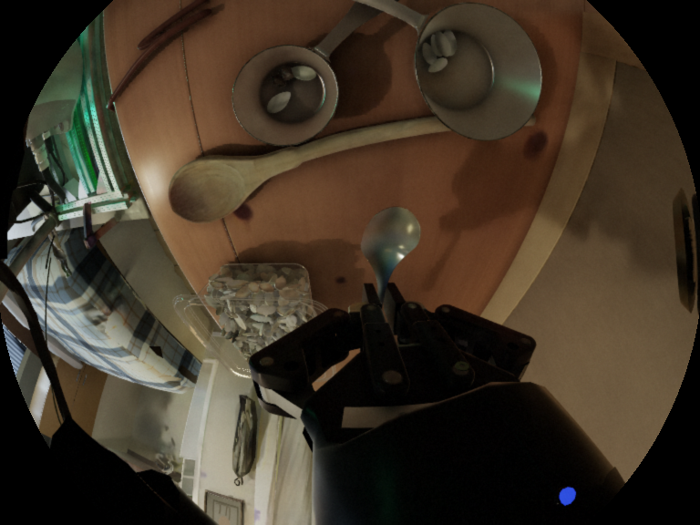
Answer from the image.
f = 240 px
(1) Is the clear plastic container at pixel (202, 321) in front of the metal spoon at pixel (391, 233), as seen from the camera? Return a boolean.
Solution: false
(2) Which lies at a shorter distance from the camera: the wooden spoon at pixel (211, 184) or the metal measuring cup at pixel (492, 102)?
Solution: the metal measuring cup
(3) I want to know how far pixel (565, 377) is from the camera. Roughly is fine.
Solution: approximately 0.15 meters
